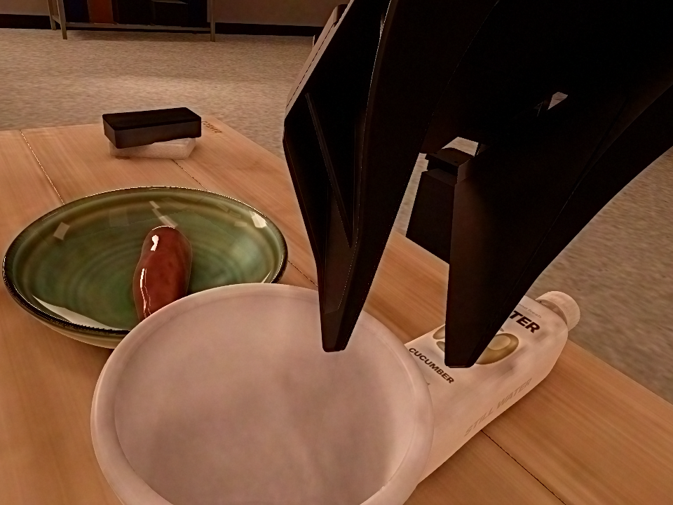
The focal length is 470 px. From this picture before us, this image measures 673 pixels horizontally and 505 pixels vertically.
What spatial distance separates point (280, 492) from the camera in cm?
23.1

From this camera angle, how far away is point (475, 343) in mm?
153

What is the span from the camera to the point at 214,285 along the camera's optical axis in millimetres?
383

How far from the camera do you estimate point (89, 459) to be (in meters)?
0.250

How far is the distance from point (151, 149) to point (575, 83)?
0.568 meters

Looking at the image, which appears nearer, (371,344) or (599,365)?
(371,344)

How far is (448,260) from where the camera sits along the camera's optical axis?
2.350ft

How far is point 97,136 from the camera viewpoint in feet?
2.140

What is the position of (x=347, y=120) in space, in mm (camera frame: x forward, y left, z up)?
(144, -3, 40)

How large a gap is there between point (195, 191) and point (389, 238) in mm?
210

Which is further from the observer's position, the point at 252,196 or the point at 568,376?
the point at 252,196

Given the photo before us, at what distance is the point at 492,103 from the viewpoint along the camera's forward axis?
0.497 ft

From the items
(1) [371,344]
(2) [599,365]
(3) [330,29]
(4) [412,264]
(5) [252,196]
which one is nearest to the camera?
(3) [330,29]

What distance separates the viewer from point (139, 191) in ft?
1.365

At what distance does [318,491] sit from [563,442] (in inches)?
7.19

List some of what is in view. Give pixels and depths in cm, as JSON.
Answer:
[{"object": "black flat block", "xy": [148, 121], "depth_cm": 59.3}, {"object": "white rectangular block", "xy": [183, 149], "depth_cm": 61.4}]

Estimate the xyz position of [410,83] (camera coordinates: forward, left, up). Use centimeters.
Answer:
(10.5, -1.6, 3.7)

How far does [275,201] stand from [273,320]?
37.4 centimetres
